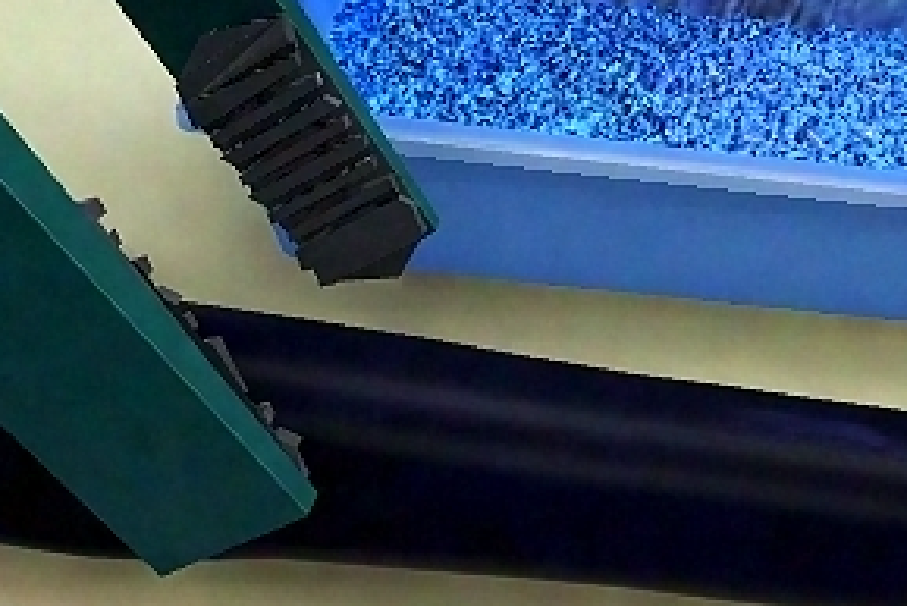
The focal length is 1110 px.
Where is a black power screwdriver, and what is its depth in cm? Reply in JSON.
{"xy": [817, 491], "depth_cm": 16.7}
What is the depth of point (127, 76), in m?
0.307
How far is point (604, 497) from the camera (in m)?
0.164
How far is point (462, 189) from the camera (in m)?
0.228
